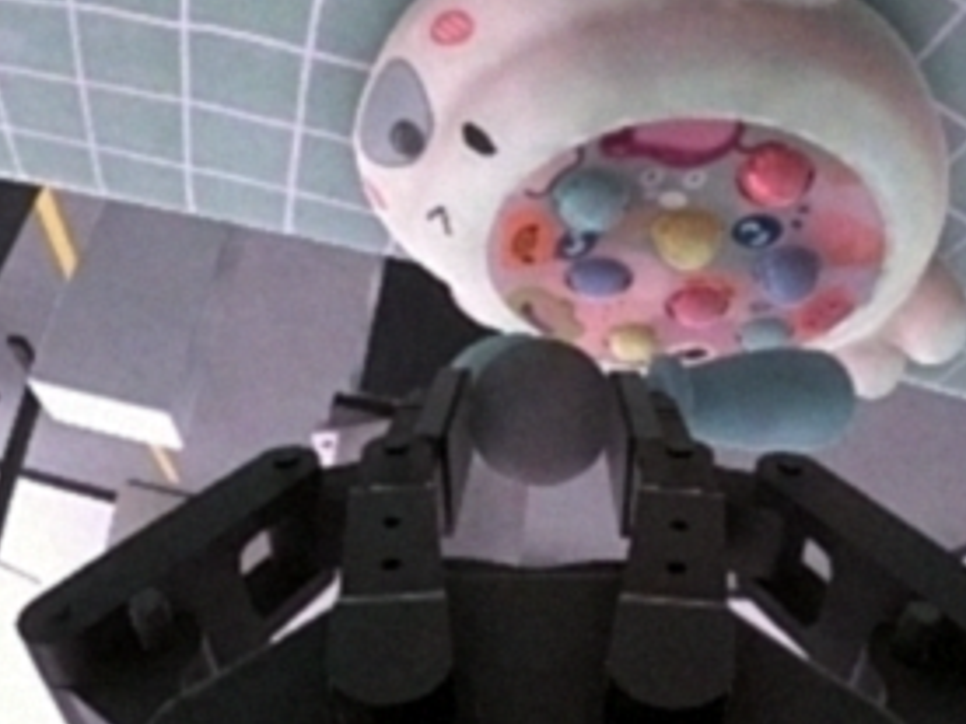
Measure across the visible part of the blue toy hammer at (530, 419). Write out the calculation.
Actual span: about 3.3 cm
Endpoints: (530, 332), (530, 485)
Span in the image = 485 - 332 = 153 px
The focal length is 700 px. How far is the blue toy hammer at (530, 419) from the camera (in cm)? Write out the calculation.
Distance from the camera = focal length * actual span / span in the image = 700 * 3.3 / 153 = 15.1 cm
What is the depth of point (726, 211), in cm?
20.5
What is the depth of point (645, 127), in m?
0.179
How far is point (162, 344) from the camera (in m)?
0.464
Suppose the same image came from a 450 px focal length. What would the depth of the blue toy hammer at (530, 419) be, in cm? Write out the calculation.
Distance from the camera = focal length * actual span / span in the image = 450 * 3.3 / 153 = 9.7 cm
